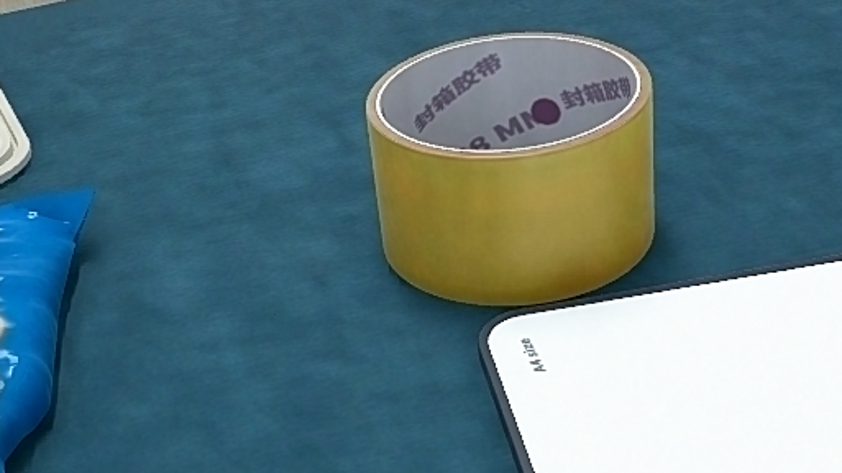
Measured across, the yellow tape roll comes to 8.2 centimeters.
